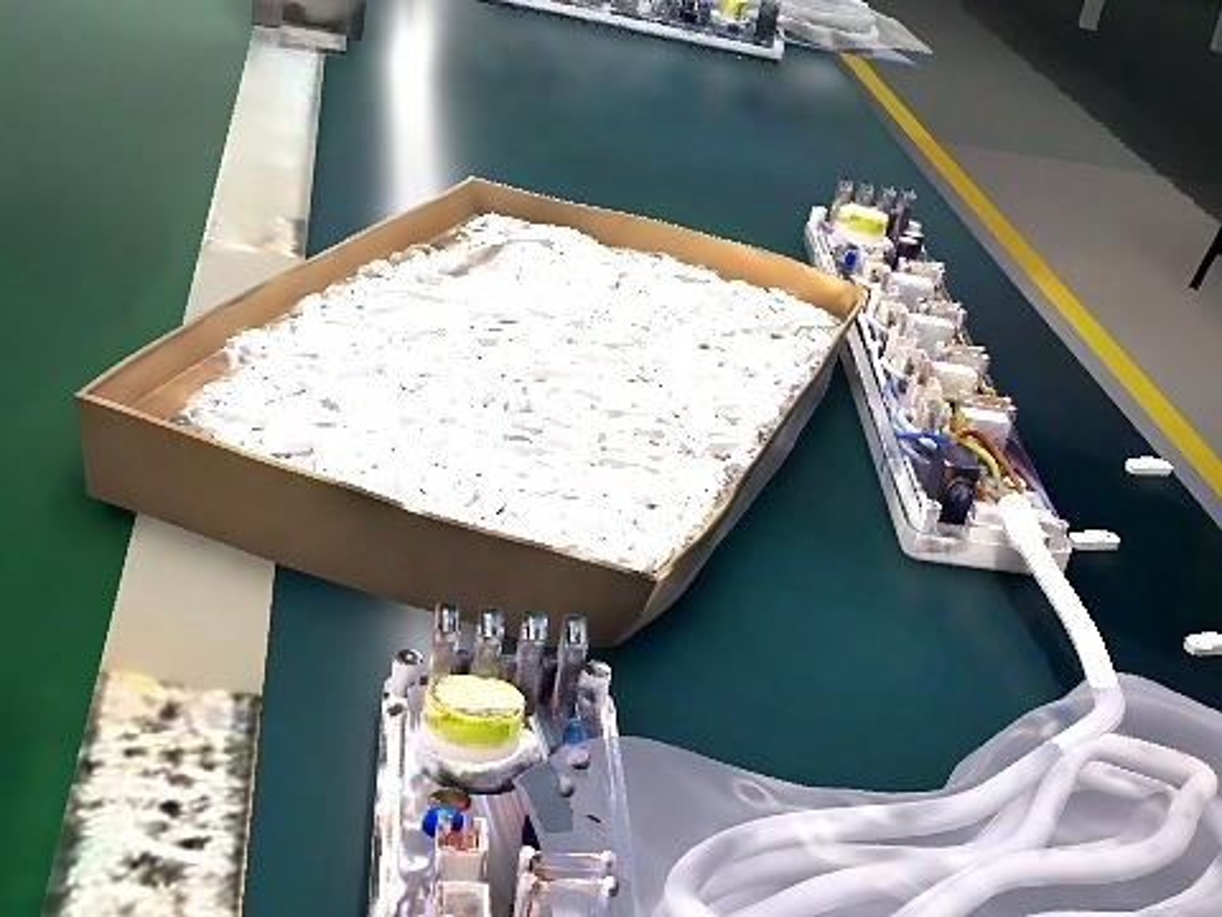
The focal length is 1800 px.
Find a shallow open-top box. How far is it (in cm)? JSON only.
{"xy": [253, 503], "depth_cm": 53.7}
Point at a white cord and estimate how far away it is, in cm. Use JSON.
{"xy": [1034, 556], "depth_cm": 60.7}
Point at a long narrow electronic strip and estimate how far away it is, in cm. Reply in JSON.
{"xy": [915, 426], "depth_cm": 69.4}
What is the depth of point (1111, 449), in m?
0.767
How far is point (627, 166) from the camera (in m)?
0.987
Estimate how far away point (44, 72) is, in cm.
93.2
